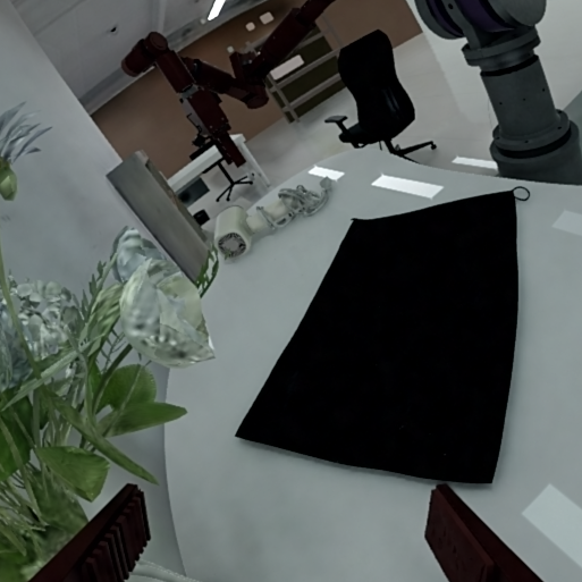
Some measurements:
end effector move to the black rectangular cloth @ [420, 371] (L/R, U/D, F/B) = Right by 10.9 centimetres, up by 0.6 centimetres and forward by 19.2 centimetres
